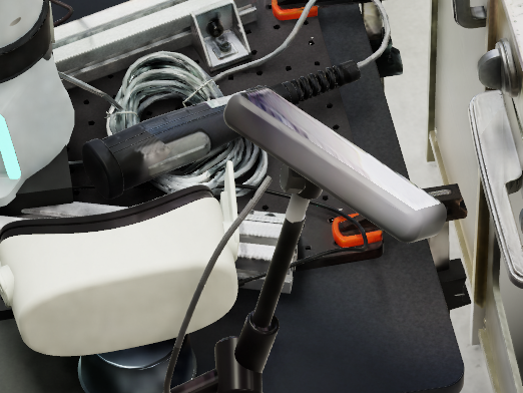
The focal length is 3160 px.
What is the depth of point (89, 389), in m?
2.527
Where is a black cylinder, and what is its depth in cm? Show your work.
Location: (124, 158)
Endpoints: (155, 117), (174, 169)
Apparent size = √((174 - 155)² + (169 - 117)²) = 55 px
Real size ≈ 4.8 cm
Depth = focal length × real size / apparent size = 3160 × 4.8 / 55 = 275.8 cm
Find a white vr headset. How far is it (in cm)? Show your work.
Location: (142, 301)
Endpoints: (104, 212), (131, 347)
Apparent size = √((131 - 104)² + (347 - 212)²) = 138 px
Real size ≈ 11.1 cm
Depth = focal length × real size / apparent size = 3160 × 11.1 / 138 = 254.2 cm
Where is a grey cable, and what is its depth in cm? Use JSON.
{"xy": [198, 83], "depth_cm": 268.6}
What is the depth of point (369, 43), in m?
2.752
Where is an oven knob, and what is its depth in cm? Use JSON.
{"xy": [493, 67], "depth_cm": 297.3}
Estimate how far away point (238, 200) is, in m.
2.634
